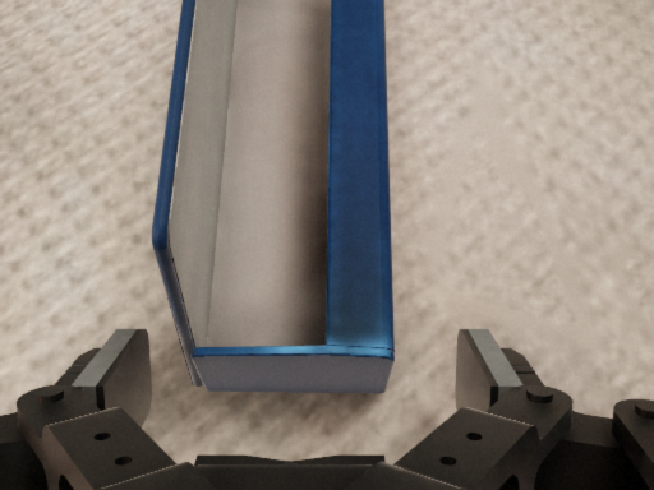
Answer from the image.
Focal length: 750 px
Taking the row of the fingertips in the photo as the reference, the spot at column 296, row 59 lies above it.
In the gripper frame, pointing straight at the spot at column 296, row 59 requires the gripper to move up.
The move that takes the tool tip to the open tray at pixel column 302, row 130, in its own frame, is 2 mm left, 52 mm up and 67 mm forward.
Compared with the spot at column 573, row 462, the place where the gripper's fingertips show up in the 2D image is higher.
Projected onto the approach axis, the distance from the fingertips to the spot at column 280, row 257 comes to 38 mm.
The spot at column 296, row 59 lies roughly 114 mm from the fingertips.
